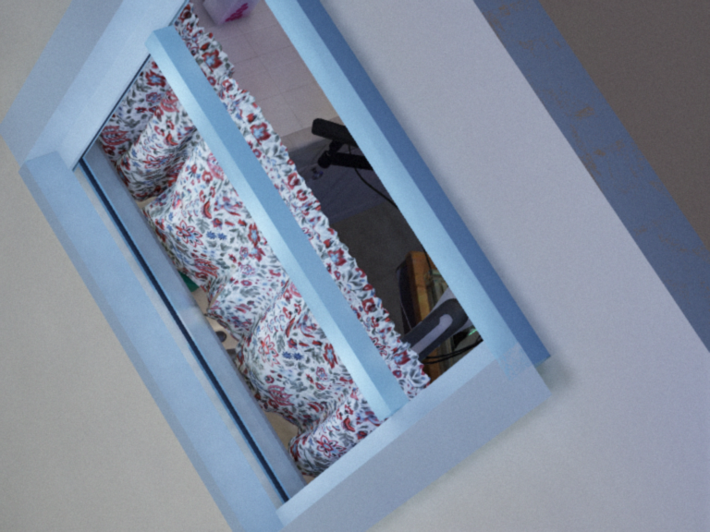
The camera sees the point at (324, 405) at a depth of 10.4 feet.
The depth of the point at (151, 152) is 10.5 feet.
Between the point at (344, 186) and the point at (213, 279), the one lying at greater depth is the point at (344, 186).
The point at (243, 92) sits 9.7 feet from the camera.
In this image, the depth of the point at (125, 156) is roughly 10.7 feet.
